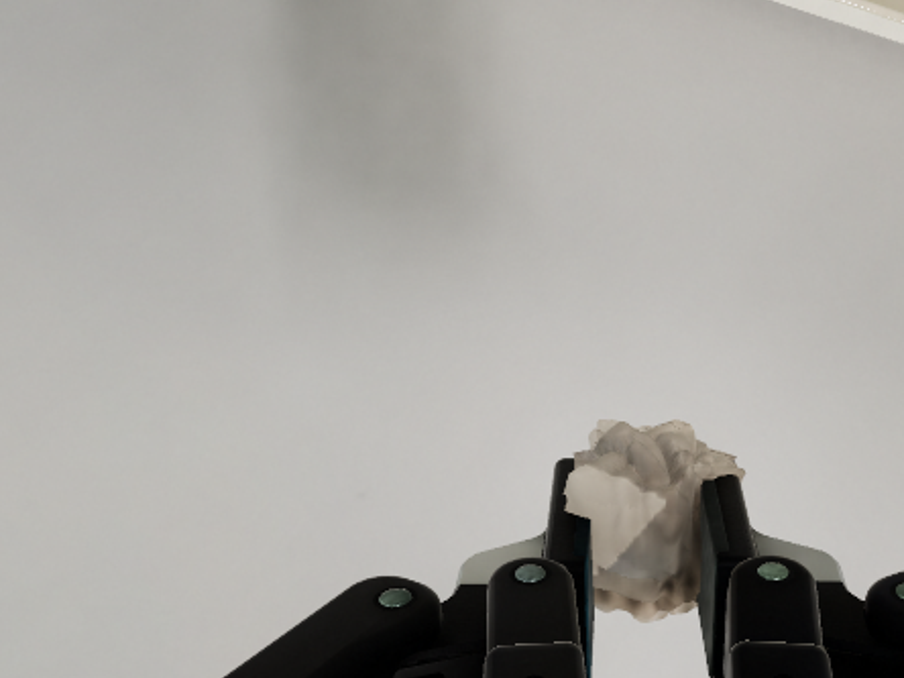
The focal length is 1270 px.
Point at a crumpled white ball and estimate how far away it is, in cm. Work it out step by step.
Position in the image: (654, 516)
Endpoints: (603, 612), (676, 419)
Size in pixels = √((676 - 603)² + (612 - 419)²) = 206 px
Actual size ≈ 3.5 cm
Depth = focal length · actual size / size in pixels = 1270 · 3.5 / 206 = 21.6 cm
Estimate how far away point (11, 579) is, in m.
0.375
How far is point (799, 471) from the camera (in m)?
0.413
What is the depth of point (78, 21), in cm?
34.0
